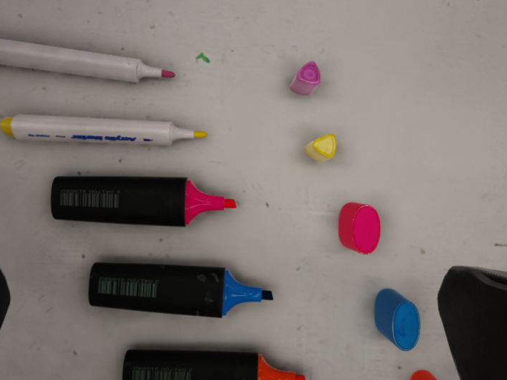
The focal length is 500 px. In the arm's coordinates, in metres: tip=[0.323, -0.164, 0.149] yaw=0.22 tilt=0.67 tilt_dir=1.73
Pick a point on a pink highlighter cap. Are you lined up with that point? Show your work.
Pink highlighter cap: pixel (358, 234)
Going straight down, the gripper lands at: (227, 210)
Gap right in the picture ≈ 0.068 m
Gap up in the picture ≈ -0.011 m
Picture right, in the arm's axes = (cos(yaw), sin(yaw)) = (cos(0.22), sin(0.22)) = (0.976, 0.218)
Picture up, in the arm's axes = (-sin(yaw), cos(yaw)) = (-0.218, 0.976)
Move = gap right · picture right + gap up · picture up = 0.068 · (0.976, 0.218) + (-0.011) · (-0.218, 0.976) = (0.069, 0.004) m
Target = tip + move = (0.323, -0.164) + (0.069, 0.004) = (0.392, -0.160) m
Length of the move = √(0.069² + 0.004²) = 0.069 m
Lined up (within 0.02 m)? 0.069 ≥ 0.02, so no
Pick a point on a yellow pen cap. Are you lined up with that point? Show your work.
Yellow pen cap: pixel (322, 144)
Going straight down, the gripper lands at: (227, 210)
Gap right in the picture ≈ 0.050 m
Gap up in the picture ≈ 0.036 m
Picture right, in the arm's axes = (cos(yaw), sin(yaw)) = (cos(0.22), sin(0.22)) = (0.976, 0.218)
Picture up, in the arm's axes = (-sin(yaw), cos(yaw)) = (-0.218, 0.976)
Move = gap right · picture right + gap up · picture up = 0.050 · (0.976, 0.218) + 0.036 · (-0.218, 0.976) = (0.041, 0.046) m
Target = tip + move = (0.323, -0.164) + (0.041, 0.046) = (0.364, -0.118) m
Length of the move = √(0.041² + 0.046²) = 0.062 m
Lined up (within 0.02 m)? 0.062 ≥ 0.02, so no
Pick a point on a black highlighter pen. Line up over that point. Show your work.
Black highlighter pen: pixel (202, 289)
Going straight down, the gripper lands at: (227, 210)
Gap right in the picture ≈ -0.014 m
Gap up in the picture ≈ -0.042 m
Picture right, in the arm's axes = (cos(yaw), sin(yaw)) = (cos(0.22), sin(0.22)) = (0.976, 0.218)
Picture up, in the arm's axes = (-sin(yaw), cos(yaw)) = (-0.218, 0.976)
Move = gap right · picture right + gap up · picture up = -0.014 · (0.976, 0.218) + (-0.042) · (-0.218, 0.976) = (-0.005, -0.044) m
Target = tip + move = (0.323, -0.164) + (-0.005, -0.044) = (0.318, -0.208) m
Length of the move = √((-0.005)² + (-0.044)²) = 0.044 m
Lined up before the move (within 0.02 m)? 0.044 ≥ 0.02, so no
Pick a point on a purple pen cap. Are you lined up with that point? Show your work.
Purple pen cap: pixel (308, 83)
Going straight down, the gripper lands at: (227, 210)
Gap right in the picture ≈ 0.043 m
Gap up in the picture ≈ 0.067 m
Picture right, in the arm's axes = (cos(yaw), sin(yaw)) = (cos(0.22), sin(0.22)) = (0.976, 0.218)
Picture up, in the arm's axes = (-sin(yaw), cos(yaw)) = (-0.218, 0.976)
Move = gap right · picture right + gap up · picture up = 0.043 · (0.976, 0.218) + 0.067 · (-0.218, 0.976) = (0.027, 0.075) m
Target = tip + move = (0.323, -0.164) + (0.027, 0.075) = (0.350, -0.089) m
Length of the move = √(0.027² + 0.075²) = 0.080 m
Lined up (within 0.02 m)? 0.080 ≥ 0.02, so no
